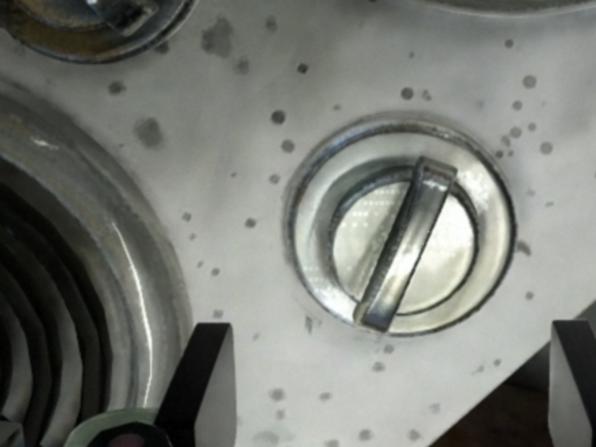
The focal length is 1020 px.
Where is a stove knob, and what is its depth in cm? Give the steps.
Pixel: (417, 223)
Endpoints: (333, 274), (475, 208)
Span in pixels = sqrt((475 - 333)^2 + (274 - 208)^2) = 157 px
Physical span: about 3.5 cm
Distance = focal length * physical span / span in pixels = 1020 * 3.5 / 157 = 22.7 cm
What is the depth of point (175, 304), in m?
0.236
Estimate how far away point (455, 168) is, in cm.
22.5
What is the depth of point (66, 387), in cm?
24.4
